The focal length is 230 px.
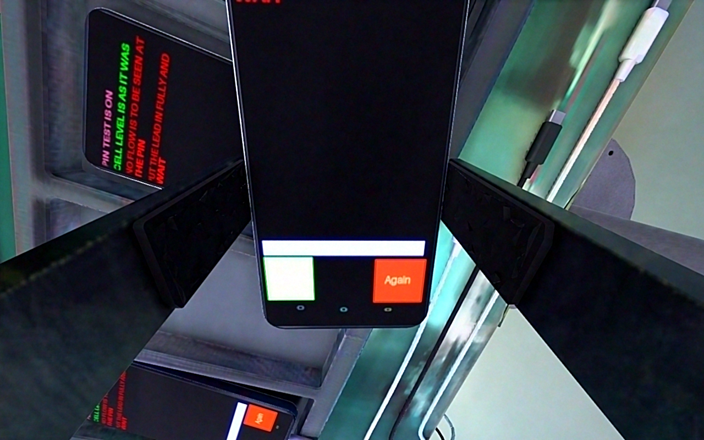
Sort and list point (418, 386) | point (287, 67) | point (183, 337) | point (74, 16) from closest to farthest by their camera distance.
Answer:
1. point (287, 67)
2. point (74, 16)
3. point (183, 337)
4. point (418, 386)

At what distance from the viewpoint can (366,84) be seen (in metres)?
0.08

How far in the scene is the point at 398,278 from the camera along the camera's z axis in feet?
0.32

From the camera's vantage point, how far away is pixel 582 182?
15.0cm

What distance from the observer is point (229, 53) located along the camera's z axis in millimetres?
115

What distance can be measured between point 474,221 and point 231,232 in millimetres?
75

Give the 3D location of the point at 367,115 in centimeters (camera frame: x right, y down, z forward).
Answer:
(0.5, -3.5, 7.9)

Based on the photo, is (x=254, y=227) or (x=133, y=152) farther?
(x=133, y=152)

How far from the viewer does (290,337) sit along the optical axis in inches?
6.80

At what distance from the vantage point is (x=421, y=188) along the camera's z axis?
87 mm

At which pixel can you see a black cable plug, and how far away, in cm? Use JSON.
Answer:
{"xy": [551, 131], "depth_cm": 13.3}

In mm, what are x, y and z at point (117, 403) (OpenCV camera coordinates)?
(-172, 134, 171)

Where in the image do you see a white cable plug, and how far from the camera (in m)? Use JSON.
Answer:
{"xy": [636, 56], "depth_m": 0.122}

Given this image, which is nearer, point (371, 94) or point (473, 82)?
point (371, 94)

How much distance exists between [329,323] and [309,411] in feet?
0.42

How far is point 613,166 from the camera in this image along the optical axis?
22.09 inches

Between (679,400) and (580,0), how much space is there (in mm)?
178

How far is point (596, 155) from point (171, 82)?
0.24 metres

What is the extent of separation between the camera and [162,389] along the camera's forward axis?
165 millimetres
